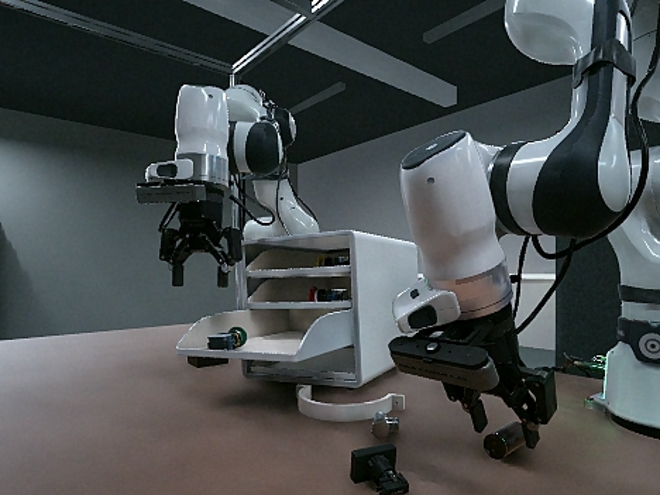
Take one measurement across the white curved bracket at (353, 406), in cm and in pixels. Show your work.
Physical span: about 14.6 cm
Endpoints: (299, 401), (390, 410)
Span in pixels = sqrt((390 - 299)^2 + (410 - 401)^2) = 91 px
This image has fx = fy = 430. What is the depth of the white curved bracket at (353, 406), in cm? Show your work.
Depth = focal length * physical span / span in pixels = 430 * 14.6 / 91 = 69.0 cm
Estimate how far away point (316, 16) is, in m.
1.534
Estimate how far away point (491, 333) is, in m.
0.448
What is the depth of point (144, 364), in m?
1.066
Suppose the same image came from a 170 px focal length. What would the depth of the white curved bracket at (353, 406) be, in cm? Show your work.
Depth = focal length * physical span / span in pixels = 170 * 14.6 / 91 = 27.3 cm
